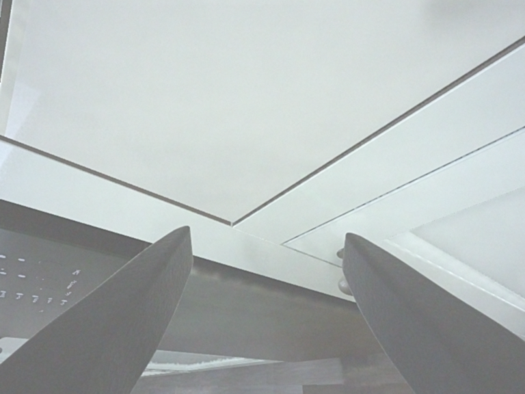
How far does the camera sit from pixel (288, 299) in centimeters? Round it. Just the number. 32
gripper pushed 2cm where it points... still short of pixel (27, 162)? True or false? true
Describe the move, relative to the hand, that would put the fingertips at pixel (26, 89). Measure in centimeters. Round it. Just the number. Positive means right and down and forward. -9, -6, 2
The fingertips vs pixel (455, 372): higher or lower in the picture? higher
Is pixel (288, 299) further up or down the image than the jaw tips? down
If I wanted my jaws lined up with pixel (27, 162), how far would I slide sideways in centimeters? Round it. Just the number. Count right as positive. -11
